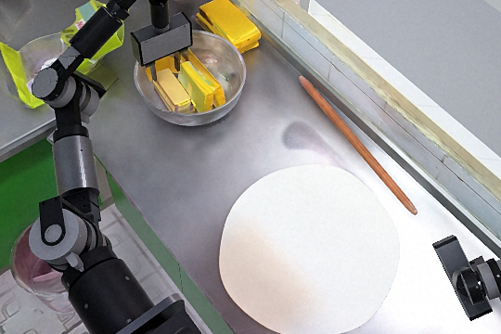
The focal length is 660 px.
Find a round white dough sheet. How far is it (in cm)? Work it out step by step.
Position in the image: (331, 276)
Endpoints: (245, 190), (371, 316)
Size in the image = √((371 - 245)² + (316 - 190)²) = 178 px
Physical size ≈ 42.2 cm
Depth = focal length × physical size / size in the image = 660 × 42.2 / 178 = 156.5 cm
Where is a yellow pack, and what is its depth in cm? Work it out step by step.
Position in the image: (217, 14)
Endpoints: (219, 33), (240, 11)
Size in the image = √((240 - 219)² + (33 - 11)²) = 30 px
Physical size ≈ 9.1 cm
Depth = focal length × physical size / size in the image = 660 × 9.1 / 30 = 200.2 cm
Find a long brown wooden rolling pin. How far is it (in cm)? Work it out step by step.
Position in the image: (374, 165)
Endpoints: (299, 76), (416, 214)
Size in the image = √((416 - 299)² + (214 - 76)²) = 181 px
Physical size ≈ 50.3 cm
Depth = focal length × physical size / size in the image = 660 × 50.3 / 181 = 183.4 cm
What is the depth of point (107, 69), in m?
1.850
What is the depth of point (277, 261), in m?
1.531
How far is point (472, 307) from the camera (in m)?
1.168
